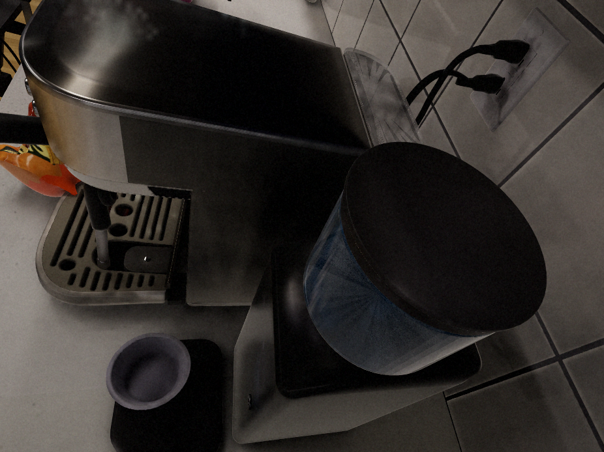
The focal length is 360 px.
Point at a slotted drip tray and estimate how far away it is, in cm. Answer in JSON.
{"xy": [54, 245], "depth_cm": 40.0}
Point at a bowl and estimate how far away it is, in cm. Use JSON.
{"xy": [160, 378], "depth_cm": 38.8}
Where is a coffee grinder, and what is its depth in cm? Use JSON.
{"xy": [350, 342], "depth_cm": 19.6}
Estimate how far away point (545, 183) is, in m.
0.384
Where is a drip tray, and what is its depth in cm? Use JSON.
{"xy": [56, 292], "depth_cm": 37.6}
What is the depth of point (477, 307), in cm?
15.5
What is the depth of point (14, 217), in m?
0.446
